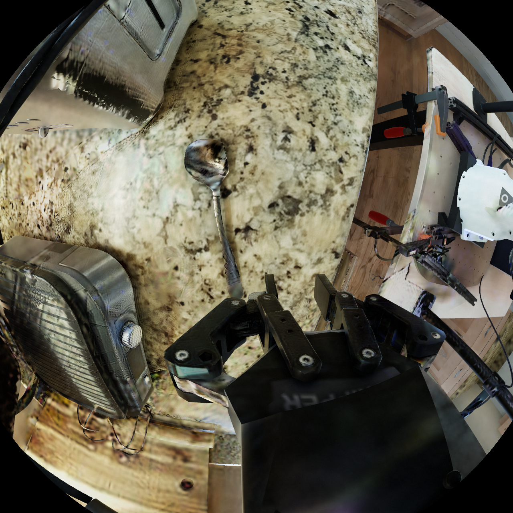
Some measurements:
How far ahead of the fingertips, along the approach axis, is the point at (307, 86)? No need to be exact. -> 6 centimeters
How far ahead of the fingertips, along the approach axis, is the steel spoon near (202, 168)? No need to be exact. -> 6 centimeters
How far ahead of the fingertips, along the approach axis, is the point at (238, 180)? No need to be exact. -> 6 centimeters
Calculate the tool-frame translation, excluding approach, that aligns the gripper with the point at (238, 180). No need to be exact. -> left by 5 centimeters, up by 9 centimeters
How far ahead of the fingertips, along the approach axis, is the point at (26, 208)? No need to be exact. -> 4 centimeters
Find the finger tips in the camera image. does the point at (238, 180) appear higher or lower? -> higher
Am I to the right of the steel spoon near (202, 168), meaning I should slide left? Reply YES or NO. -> YES
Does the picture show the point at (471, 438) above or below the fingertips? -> below
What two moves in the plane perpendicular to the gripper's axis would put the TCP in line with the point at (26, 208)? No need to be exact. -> left by 39 centimeters, up by 9 centimeters
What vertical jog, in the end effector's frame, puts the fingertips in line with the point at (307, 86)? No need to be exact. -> up by 20 centimeters
